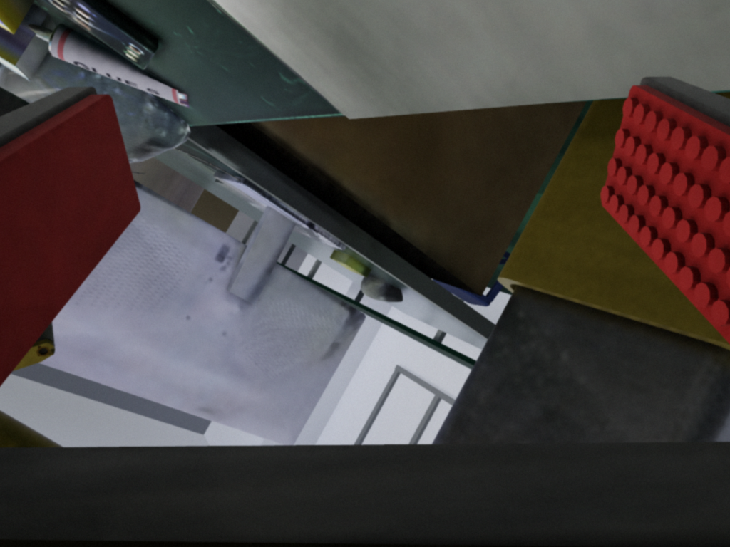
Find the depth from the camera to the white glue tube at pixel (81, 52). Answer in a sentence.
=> In this image, the depth of the white glue tube at pixel (81, 52) is roughly 490 millimetres.
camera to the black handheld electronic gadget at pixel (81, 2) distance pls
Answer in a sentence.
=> The camera is separated from the black handheld electronic gadget at pixel (81, 2) by 364 millimetres.
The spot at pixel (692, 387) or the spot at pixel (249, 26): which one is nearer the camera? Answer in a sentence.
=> Weighing the spot at pixel (692, 387) against the spot at pixel (249, 26) for camera distance, the nearer is the spot at pixel (692, 387).
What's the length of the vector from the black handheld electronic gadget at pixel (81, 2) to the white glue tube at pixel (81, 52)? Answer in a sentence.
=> The Euclidean distance from the black handheld electronic gadget at pixel (81, 2) to the white glue tube at pixel (81, 52) measures 145 millimetres.
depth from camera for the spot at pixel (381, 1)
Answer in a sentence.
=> The camera is separated from the spot at pixel (381, 1) by 198 millimetres.
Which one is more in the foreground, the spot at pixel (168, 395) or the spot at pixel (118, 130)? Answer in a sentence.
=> Looking at the spot at pixel (168, 395) and the spot at pixel (118, 130), what sits nearer the lens is the spot at pixel (118, 130).
